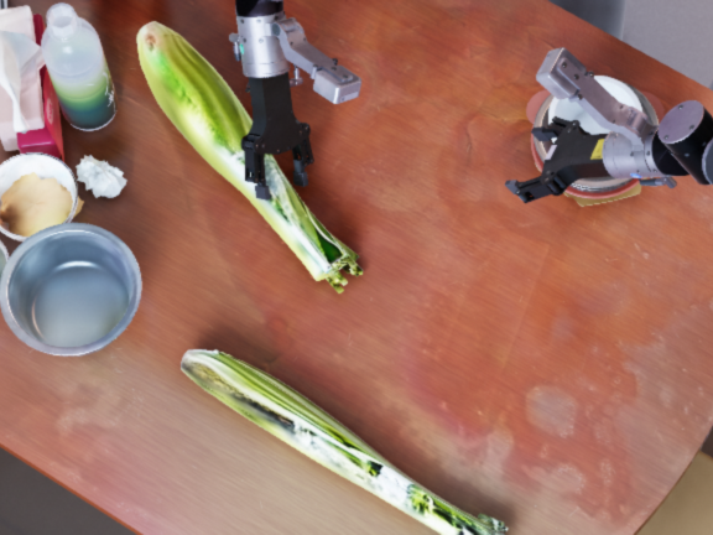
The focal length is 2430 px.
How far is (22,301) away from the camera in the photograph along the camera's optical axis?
9.597 ft

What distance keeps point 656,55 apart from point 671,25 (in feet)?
0.179

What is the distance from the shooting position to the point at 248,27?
286.4cm

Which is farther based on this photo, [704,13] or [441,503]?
[704,13]

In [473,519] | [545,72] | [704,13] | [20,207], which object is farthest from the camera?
[704,13]

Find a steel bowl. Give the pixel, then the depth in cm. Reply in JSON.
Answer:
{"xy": [81, 304], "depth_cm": 294.2}

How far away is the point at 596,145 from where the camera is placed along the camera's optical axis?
2.718 meters

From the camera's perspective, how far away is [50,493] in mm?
3652

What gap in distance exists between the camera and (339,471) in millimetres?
2815

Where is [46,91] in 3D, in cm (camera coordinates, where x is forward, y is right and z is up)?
(296.3, -37.8, 21.5)

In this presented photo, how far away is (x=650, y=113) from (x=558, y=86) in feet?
1.182

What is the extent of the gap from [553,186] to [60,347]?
60.8 centimetres

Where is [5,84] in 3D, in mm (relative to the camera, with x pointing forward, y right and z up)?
(2897, -418, 217)

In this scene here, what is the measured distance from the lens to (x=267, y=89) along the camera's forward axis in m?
2.894

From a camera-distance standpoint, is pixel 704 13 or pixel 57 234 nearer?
pixel 57 234

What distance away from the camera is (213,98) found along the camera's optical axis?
2965 mm

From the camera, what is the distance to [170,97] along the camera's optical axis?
297.6 cm

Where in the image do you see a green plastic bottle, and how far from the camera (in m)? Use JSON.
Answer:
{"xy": [84, 58], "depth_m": 2.869}

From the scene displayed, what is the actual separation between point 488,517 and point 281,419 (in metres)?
0.265
